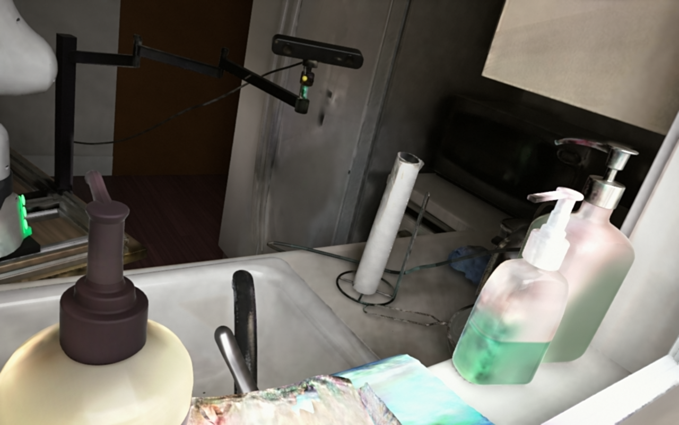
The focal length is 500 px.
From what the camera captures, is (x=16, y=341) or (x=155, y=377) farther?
(x=16, y=341)

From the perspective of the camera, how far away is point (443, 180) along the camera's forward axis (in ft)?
6.082

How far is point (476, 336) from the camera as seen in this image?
39.8 cm

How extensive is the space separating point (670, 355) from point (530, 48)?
0.430 metres

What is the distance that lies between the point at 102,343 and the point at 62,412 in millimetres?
23

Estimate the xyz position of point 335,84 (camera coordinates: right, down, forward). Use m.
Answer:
(-0.014, -0.442, 1.728)

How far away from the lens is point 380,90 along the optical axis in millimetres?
1609

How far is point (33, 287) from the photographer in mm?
774

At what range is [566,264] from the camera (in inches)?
16.00

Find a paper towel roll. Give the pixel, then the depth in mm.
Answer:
(366, 277), 979 mm

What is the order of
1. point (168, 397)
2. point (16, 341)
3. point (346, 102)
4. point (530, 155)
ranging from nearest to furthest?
point (168, 397) < point (16, 341) < point (530, 155) < point (346, 102)

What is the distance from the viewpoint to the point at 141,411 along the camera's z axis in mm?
165

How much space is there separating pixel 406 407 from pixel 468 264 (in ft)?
2.702

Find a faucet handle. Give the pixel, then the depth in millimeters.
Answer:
[237, 365], 495 millimeters

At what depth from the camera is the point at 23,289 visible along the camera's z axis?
2.496ft

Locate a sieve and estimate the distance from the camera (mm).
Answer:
(464, 314), 941 mm

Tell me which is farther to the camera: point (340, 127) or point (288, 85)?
point (288, 85)

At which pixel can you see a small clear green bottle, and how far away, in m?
(501, 317), 0.382 m

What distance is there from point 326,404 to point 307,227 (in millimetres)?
1610

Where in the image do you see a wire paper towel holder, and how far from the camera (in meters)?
[404,263], 0.980 meters

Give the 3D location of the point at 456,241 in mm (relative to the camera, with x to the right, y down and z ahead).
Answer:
(318, 78, 1358)

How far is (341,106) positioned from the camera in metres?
1.709
